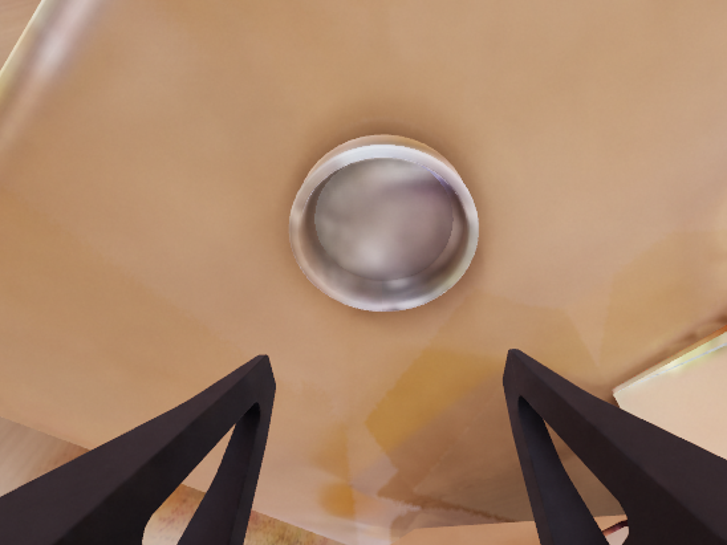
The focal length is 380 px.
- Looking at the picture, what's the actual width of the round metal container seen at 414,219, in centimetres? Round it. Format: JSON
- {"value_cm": 8}
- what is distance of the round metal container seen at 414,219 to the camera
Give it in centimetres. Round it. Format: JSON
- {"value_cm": 17}
